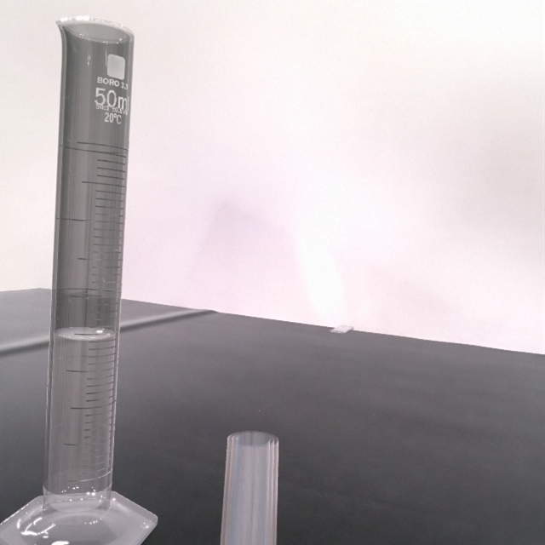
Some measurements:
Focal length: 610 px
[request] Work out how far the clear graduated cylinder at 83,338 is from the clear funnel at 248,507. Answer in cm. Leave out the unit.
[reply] 17.3
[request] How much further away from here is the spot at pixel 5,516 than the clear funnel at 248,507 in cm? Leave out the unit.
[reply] 19.0
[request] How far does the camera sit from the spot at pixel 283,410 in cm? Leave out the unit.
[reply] 43.4
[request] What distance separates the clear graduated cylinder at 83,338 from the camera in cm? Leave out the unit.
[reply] 22.8
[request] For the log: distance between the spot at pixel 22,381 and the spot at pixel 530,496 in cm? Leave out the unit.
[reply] 35.6
